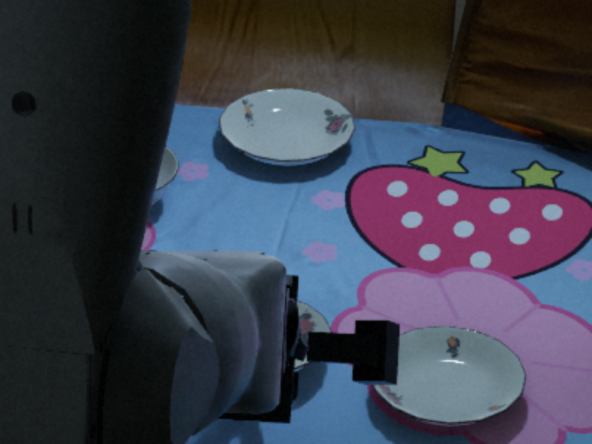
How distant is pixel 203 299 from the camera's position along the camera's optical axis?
4.149 feet

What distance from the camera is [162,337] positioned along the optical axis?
1.112 meters

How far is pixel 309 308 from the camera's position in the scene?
186.4 cm

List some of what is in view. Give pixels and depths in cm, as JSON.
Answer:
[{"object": "small white saucer", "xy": [293, 122], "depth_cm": 210.7}, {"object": "large white flowered plate", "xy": [464, 381], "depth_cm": 181.7}]

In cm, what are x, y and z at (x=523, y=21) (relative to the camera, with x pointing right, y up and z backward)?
(19.8, 17.4, -212.7)

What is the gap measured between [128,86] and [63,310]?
4.05 inches

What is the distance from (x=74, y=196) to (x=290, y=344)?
1.732ft

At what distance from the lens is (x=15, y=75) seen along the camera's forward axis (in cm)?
103.2

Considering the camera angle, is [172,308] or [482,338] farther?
[482,338]

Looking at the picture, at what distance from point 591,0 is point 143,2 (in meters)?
1.130

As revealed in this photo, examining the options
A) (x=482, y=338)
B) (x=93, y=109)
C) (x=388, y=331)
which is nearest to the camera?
(x=93, y=109)

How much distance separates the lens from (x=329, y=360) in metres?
1.671

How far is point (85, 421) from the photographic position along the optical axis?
1084 mm

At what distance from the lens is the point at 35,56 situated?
1.028 meters

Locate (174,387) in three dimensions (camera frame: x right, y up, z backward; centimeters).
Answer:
(-5.5, -7.5, -111.3)

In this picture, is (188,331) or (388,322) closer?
(188,331)

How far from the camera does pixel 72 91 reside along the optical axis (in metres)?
1.032

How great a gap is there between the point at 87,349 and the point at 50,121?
0.104 m
